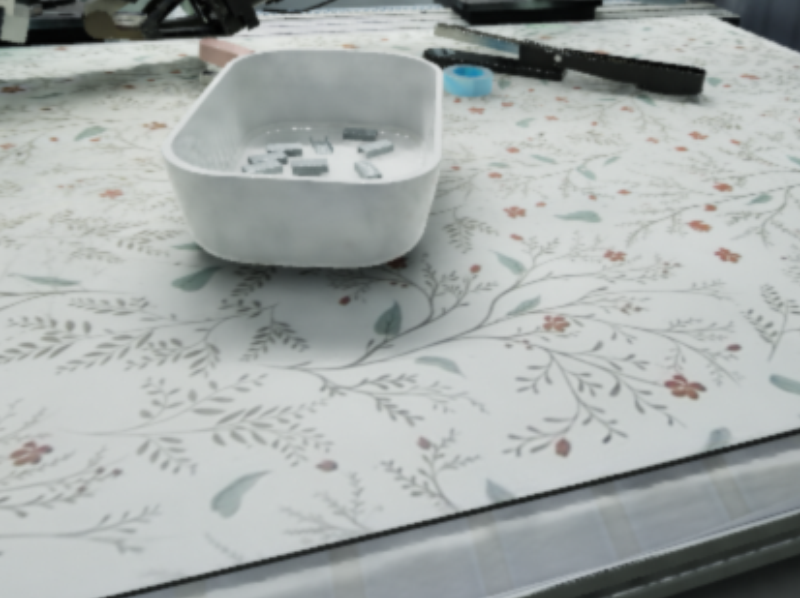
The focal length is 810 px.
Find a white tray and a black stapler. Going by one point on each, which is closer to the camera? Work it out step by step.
White tray: pixel (289, 209), depth ≈ 44.6 cm
Black stapler: pixel (678, 82), depth ≈ 79.0 cm
Depths: 44.6 < 79.0
Answer: white tray
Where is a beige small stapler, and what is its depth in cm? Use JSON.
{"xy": [103, 16], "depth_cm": 75.8}
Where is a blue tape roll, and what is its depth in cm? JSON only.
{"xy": [461, 86], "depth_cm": 76.8}
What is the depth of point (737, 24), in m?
1.150
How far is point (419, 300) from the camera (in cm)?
45.9
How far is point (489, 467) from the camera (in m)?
0.347
